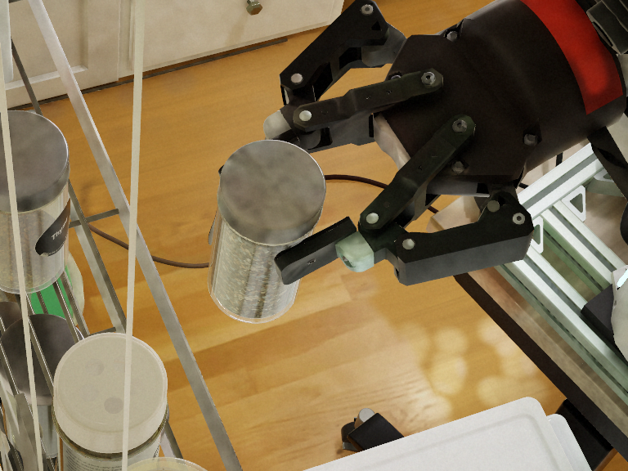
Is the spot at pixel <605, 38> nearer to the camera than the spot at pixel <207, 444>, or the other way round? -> spot at pixel <605, 38>
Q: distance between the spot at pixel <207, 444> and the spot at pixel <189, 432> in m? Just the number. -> 0.04
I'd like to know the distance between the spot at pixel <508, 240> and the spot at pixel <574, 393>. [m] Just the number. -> 1.11
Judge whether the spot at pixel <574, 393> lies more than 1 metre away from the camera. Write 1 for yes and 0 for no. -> 1
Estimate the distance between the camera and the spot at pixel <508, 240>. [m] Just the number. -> 0.57
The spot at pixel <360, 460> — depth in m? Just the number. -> 1.37
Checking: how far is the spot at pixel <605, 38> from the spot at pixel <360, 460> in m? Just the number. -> 0.89
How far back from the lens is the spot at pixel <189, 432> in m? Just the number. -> 2.39
